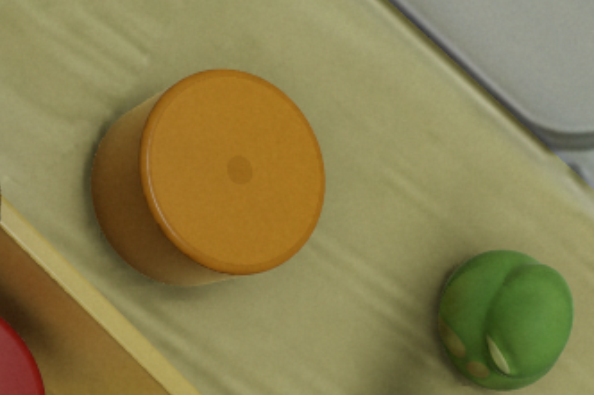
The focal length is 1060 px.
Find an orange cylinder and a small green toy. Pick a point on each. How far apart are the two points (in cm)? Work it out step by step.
Orange cylinder: pixel (174, 179), depth ≈ 26.2 cm
Small green toy: pixel (498, 340), depth ≈ 32.9 cm
Gap in the image plane ≈ 10.0 cm
Depth gap = 32.9 - 26.2 = 6.7 cm
Total distance = √(gap in the image plane² + depth gap²) = √(10.0² + 6.7²) = 12.0 cm
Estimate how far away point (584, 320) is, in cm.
39.0
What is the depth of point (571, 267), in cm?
38.9
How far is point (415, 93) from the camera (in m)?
0.36
